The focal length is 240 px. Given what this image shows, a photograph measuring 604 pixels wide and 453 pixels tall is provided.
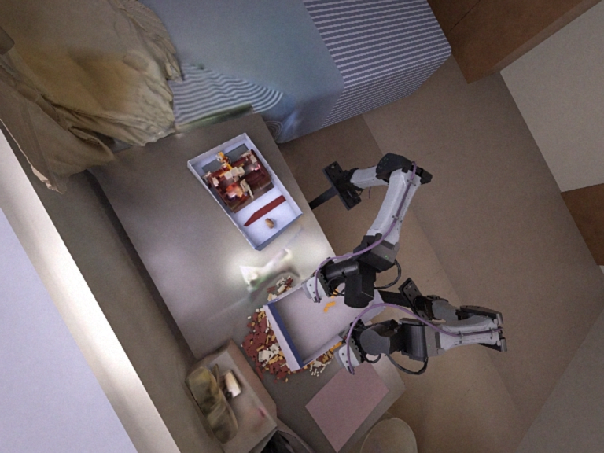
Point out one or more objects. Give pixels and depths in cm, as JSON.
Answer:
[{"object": "flat pink rectangle", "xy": [349, 403], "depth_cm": 88.8}, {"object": "partly built model", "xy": [242, 188], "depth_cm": 84.9}, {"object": "long dark red plate", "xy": [281, 200], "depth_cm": 92.1}]

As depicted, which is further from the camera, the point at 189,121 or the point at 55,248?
the point at 189,121

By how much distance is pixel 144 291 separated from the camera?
73.3 centimetres

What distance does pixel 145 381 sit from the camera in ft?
1.549

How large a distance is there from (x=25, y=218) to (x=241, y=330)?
0.605 metres

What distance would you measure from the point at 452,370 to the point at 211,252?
72.74 inches

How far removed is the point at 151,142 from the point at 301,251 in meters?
0.650

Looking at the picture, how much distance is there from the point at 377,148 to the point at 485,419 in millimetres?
2087

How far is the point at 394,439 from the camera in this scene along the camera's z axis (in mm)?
1204

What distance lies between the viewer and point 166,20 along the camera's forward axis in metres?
0.922

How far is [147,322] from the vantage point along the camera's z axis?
2.083 feet

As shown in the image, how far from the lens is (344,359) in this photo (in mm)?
585

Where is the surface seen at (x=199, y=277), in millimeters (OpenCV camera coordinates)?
(-343, 169, 792)

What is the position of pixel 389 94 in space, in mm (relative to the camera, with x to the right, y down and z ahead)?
(590, -886, 1595)

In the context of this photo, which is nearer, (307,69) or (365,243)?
(365,243)

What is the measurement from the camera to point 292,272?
89.9 centimetres

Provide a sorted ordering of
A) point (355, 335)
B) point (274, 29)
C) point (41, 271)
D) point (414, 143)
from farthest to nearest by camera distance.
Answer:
point (414, 143) > point (274, 29) > point (355, 335) > point (41, 271)

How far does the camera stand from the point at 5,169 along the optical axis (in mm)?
442
